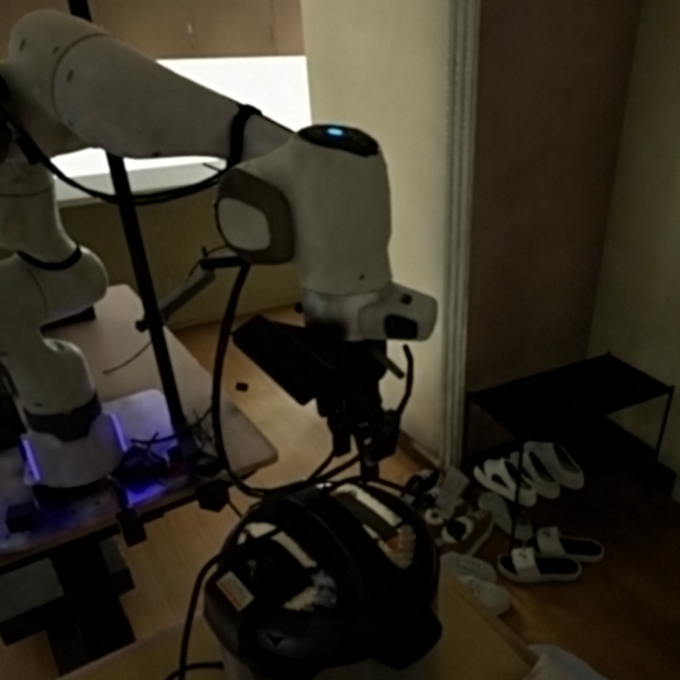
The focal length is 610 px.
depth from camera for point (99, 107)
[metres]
~0.67 m
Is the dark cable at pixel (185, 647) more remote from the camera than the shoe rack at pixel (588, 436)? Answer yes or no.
no
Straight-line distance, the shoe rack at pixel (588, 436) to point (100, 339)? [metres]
~1.69 m
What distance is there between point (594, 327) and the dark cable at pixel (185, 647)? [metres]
~2.07 m
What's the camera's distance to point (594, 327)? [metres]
~2.34 m
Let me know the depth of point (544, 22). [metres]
~1.74 m
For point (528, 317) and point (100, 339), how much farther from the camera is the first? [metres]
~0.35 m
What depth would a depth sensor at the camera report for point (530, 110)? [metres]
~1.83 m
